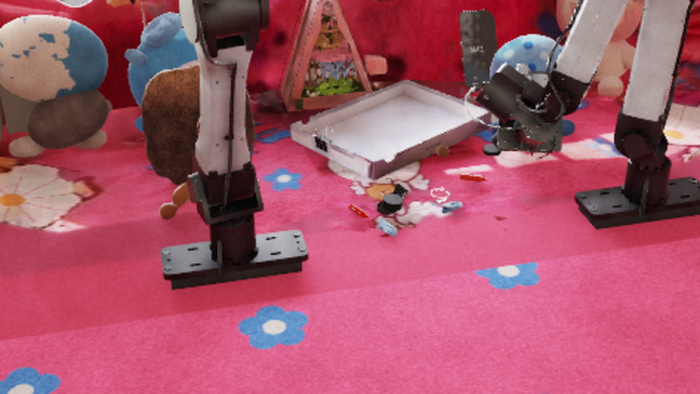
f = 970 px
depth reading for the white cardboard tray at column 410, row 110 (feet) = 5.9
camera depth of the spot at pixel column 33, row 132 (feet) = 5.4
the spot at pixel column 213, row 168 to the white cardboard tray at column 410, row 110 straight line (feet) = 2.1
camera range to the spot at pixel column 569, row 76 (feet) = 4.6
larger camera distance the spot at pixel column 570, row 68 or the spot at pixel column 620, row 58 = spot at pixel column 620, row 58
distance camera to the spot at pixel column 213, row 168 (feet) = 4.1
